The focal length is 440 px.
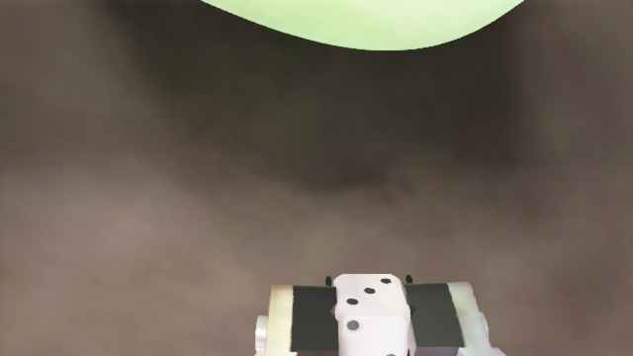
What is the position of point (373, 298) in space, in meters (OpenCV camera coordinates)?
(0.012, 0.026, 0.095)

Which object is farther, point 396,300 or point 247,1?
point 396,300

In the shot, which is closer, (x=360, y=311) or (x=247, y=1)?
(x=247, y=1)

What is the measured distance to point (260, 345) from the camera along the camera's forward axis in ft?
0.30

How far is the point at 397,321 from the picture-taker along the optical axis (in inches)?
3.61

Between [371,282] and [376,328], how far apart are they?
1.2cm

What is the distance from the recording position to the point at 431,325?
3.48 inches

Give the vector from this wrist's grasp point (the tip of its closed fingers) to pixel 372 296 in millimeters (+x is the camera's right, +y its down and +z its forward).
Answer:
(0, -2, -8)

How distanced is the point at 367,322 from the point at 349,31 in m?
0.06

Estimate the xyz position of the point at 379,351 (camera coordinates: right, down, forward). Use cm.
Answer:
(1.3, 3.7, 9.4)

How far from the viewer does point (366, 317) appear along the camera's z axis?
0.300 feet

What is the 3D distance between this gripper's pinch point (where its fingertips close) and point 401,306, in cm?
1.3

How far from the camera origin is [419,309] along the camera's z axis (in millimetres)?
91

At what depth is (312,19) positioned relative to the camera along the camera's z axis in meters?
0.05

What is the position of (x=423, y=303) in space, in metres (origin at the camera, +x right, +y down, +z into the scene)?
(0.022, 0.026, 0.092)

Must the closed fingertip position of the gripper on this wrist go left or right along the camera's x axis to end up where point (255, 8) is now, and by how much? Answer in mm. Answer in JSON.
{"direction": "left", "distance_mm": 19}

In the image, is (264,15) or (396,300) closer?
(264,15)

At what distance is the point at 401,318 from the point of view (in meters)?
0.09

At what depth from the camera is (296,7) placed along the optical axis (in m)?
0.05

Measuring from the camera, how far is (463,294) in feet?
0.31
